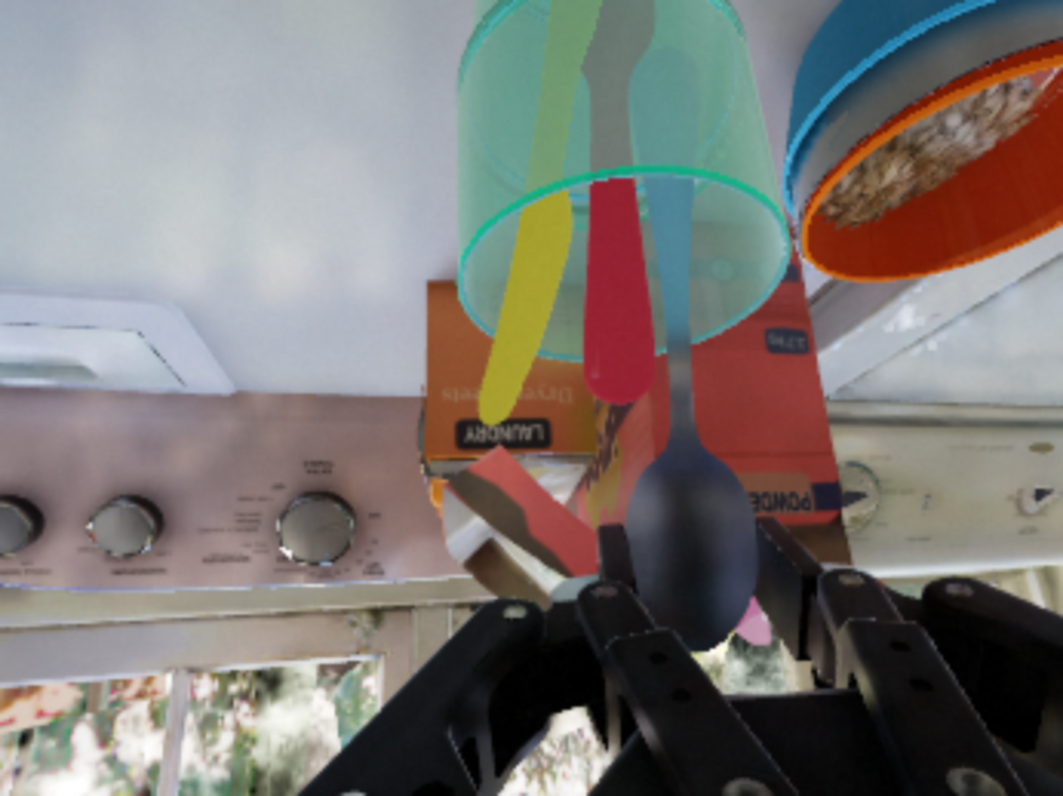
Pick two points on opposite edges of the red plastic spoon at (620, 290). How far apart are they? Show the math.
Real size ≈ 1.9 cm
Opposite edges: (587, 290), (648, 290)
Apparent size = 648 − 587 = 61 px
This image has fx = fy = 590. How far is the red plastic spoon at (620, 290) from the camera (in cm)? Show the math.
Distance from the camera = focal length × real size ÷ apparent size = 590 × 1.9 ÷ 61 = 18.4 cm
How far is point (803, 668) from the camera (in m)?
0.946
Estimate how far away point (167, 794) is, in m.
0.705
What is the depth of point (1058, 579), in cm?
103.7
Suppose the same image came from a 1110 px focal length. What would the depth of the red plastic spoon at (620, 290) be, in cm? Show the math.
Distance from the camera = focal length × real size ÷ apparent size = 1110 × 1.9 ÷ 61 = 34.6 cm
